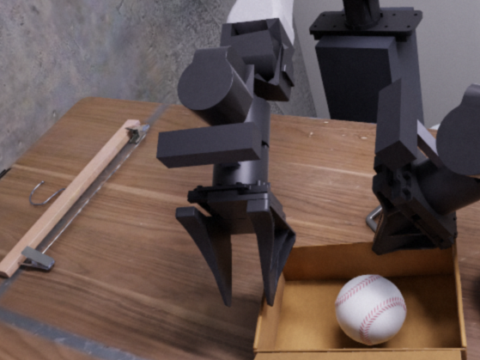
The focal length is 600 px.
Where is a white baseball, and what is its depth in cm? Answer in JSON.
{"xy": [375, 305], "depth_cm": 58.5}
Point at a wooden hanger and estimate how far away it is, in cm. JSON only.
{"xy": [108, 150], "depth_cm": 101.3}
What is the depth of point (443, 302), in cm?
64.4
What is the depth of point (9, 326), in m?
0.803
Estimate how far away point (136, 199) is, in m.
0.923
